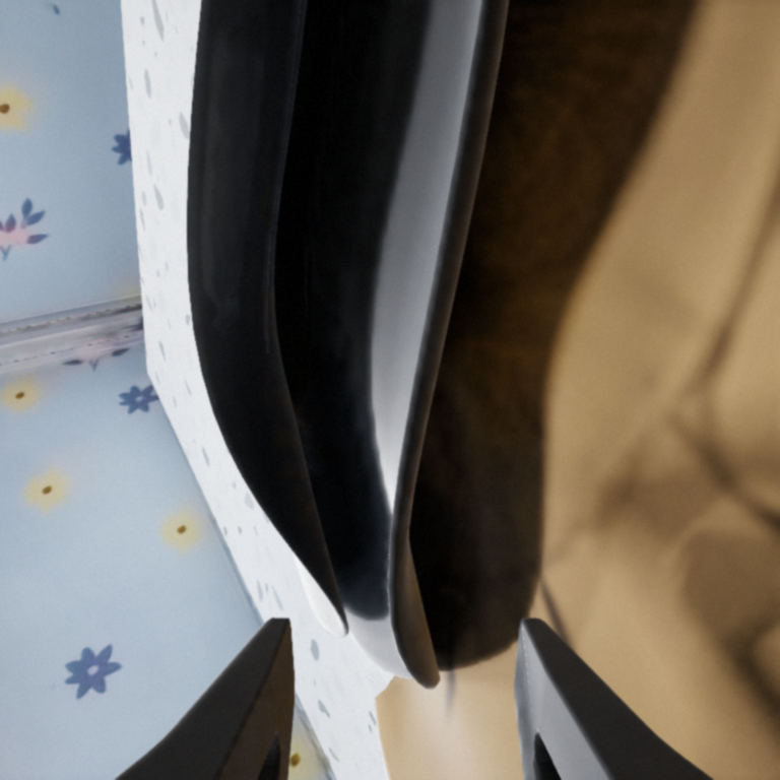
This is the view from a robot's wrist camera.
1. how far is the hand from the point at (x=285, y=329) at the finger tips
~136 mm.
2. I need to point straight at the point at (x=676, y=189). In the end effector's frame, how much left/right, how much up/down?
Right by 40 mm, up by 59 mm.
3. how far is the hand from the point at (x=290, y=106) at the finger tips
~110 mm.
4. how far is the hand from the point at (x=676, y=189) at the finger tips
~79 mm.
